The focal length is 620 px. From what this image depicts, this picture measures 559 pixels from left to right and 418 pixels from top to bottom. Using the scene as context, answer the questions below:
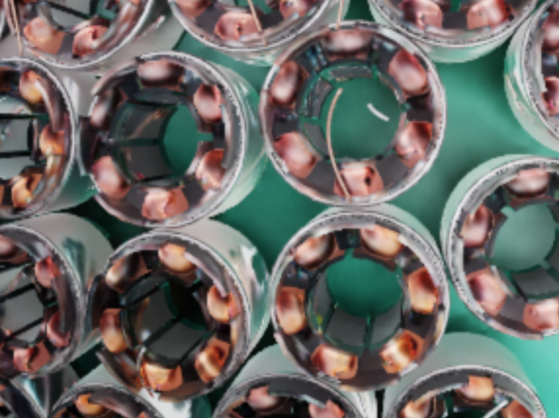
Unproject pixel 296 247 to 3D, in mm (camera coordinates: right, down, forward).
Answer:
(4, 9, 148)

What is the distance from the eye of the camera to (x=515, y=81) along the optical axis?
14.3 centimetres

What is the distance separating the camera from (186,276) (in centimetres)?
15.5

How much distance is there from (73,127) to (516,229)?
12.6 cm

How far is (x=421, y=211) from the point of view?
0.576 feet

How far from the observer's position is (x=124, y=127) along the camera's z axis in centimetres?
15.6

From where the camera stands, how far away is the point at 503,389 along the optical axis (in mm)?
135

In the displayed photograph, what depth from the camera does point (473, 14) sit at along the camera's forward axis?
0.434 ft

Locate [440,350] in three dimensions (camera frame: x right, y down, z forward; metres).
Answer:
(0.042, 0.037, 0.158)

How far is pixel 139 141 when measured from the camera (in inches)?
6.72

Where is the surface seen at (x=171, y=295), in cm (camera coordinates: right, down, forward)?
(-3.4, 2.6, 19.0)

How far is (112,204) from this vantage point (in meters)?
0.15

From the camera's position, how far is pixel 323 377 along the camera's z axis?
0.15m

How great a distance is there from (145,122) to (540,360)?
13.5 cm

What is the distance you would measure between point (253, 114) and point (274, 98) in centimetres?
1.5

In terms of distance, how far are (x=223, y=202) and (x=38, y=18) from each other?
0.233 feet

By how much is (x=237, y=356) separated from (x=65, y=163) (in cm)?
6.7
